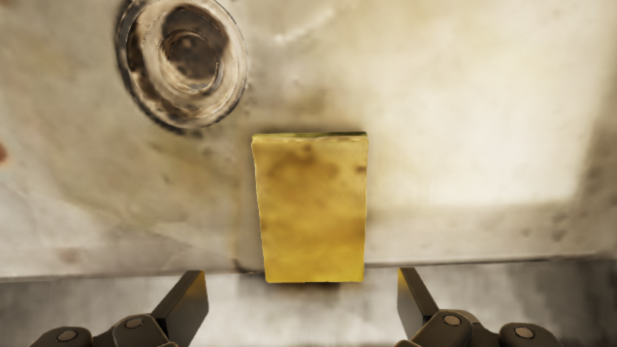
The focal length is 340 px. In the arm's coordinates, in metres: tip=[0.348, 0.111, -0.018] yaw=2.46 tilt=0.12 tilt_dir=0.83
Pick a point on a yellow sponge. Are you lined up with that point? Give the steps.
Yellow sponge: pixel (320, 233)
Where the gripper would land: (308, 218)
Gap right in the image ≈ 0.007 m
Gap up in the image ≈ -0.011 m
Image right, in the arm's axes = (cos(yaw), sin(yaw)) = (cos(2.46), sin(2.46)) = (-0.777, 0.630)
Image up, in the arm's axes = (-sin(yaw), cos(yaw)) = (-0.630, -0.777)
Move = gap right × image right + gap up × image up = 0.007 × (-0.777, 0.630) + (-0.011) × (-0.630, -0.777) = (0.001, 0.013) m
Goal = tip + move = (0.348, 0.111) + (0.001, 0.013) = (0.349, 0.124) m
Length of the move = √(0.001² + 0.013²) = 0.013 m
Lined up (within 0.02 m)? 0.013 < 0.02, so yes
